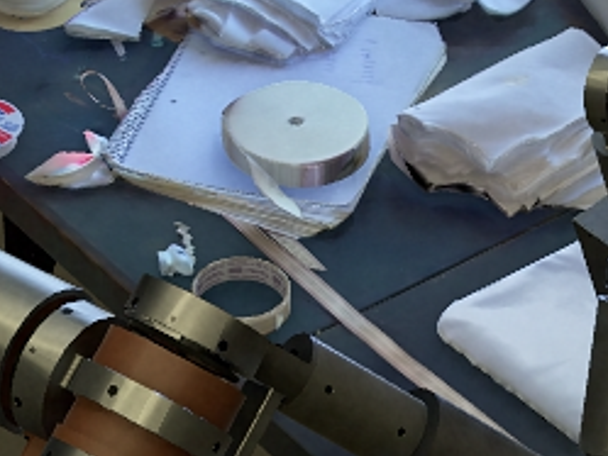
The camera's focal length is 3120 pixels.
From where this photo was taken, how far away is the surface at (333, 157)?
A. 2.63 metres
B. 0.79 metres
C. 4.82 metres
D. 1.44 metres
A
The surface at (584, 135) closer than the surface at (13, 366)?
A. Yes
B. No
B
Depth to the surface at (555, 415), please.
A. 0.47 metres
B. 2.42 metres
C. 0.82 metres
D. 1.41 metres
B
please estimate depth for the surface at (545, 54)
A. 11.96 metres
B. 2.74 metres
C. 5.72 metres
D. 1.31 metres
B
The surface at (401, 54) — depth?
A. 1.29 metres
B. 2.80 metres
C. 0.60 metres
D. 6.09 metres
B
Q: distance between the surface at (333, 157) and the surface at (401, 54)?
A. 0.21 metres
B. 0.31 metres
A
